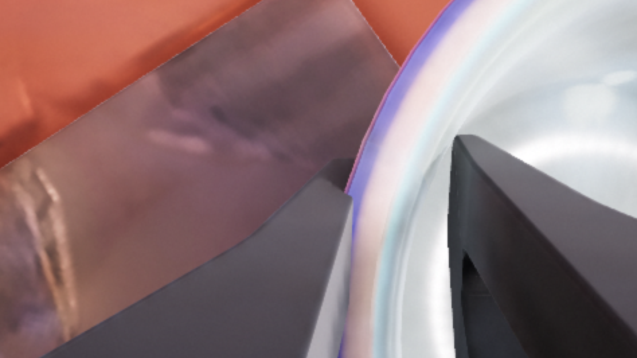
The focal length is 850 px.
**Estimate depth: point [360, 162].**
~78 millimeters

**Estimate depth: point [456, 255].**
~92 millimeters

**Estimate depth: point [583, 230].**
~55 millimeters

